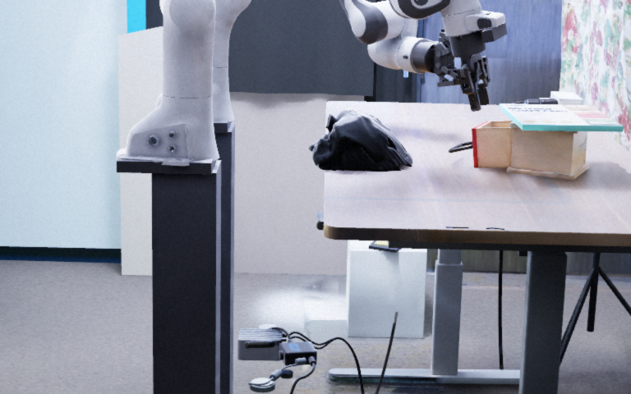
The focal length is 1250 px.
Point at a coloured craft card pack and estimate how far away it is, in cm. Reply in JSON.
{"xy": [582, 112], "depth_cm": 279.7}
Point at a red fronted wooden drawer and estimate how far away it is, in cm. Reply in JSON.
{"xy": [498, 154], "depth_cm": 276.9}
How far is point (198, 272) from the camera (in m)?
2.739
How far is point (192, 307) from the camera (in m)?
2.757
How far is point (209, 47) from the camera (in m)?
2.657
